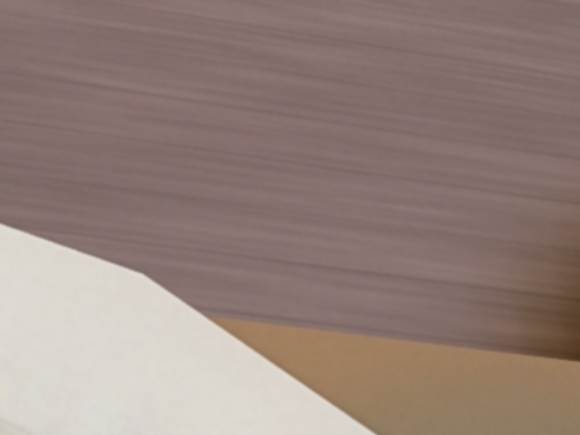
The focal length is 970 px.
How far from the camera would you say the spot at pixel (186, 388) is (mm)? Answer in JSON. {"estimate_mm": 540}
Report the depth value at the spot at pixel (127, 317). Report lengths in mm. Answer in JSON. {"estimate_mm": 558}
Let me know the depth of the spot at pixel (148, 306). Report lengths in mm. Answer in JSON. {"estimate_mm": 565}
I'd like the distance from the camera to the spot at pixel (201, 407). Report lengths in mm. Answer in JSON. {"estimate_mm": 535}
Is the spot at pixel (200, 379) less than 330 millimetres out from the lens? Answer in JSON. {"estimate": false}
